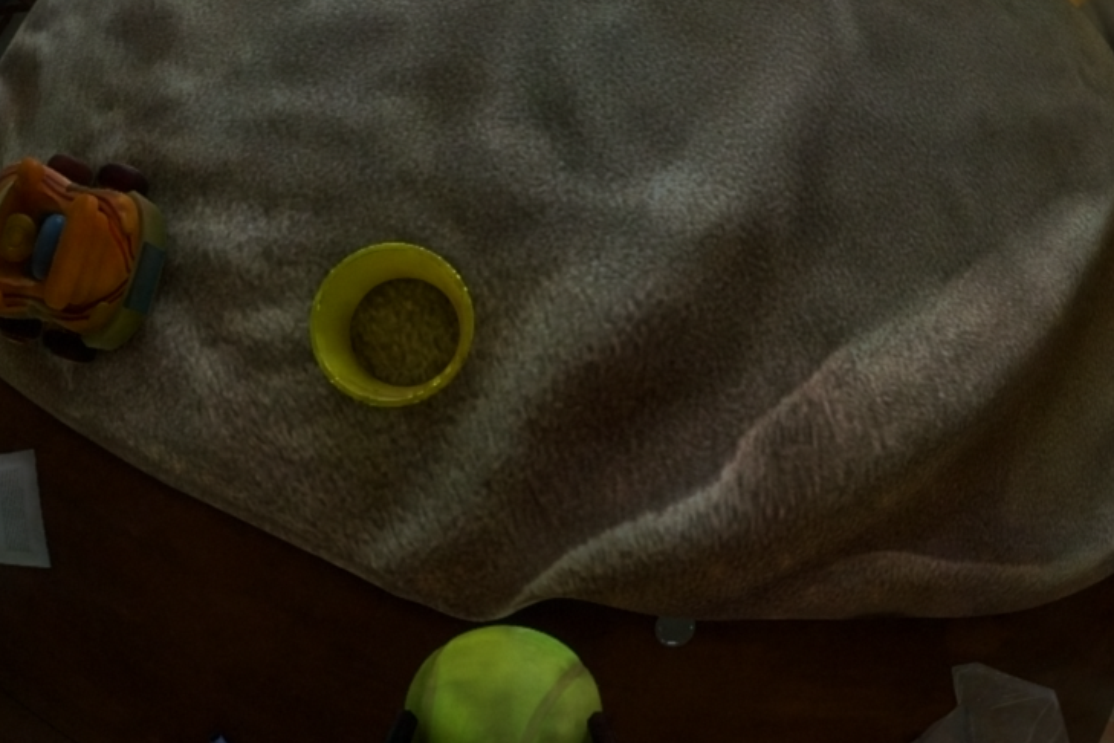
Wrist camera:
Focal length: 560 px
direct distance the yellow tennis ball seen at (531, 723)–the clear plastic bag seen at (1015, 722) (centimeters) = 31
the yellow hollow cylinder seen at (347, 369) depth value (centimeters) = 21
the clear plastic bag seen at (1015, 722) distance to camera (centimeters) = 17
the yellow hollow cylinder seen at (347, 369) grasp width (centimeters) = 6
